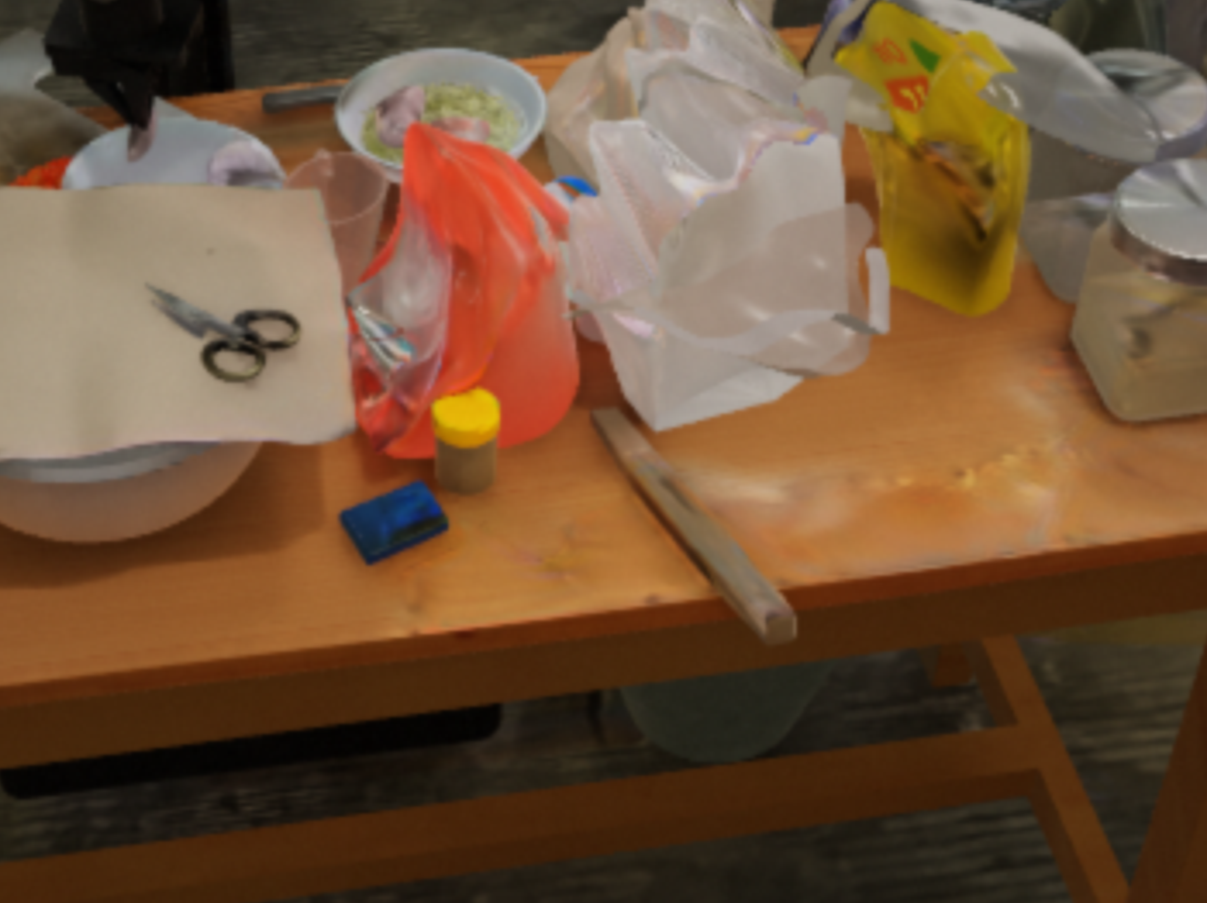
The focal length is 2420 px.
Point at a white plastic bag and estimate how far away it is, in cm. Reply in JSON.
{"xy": [712, 260], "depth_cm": 160.3}
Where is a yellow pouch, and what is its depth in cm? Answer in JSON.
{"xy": [922, 139], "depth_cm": 167.0}
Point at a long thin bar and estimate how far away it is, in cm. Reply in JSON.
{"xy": [691, 535], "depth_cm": 155.2}
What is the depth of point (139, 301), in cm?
160.9
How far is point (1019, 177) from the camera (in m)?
1.66
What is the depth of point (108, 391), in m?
1.54
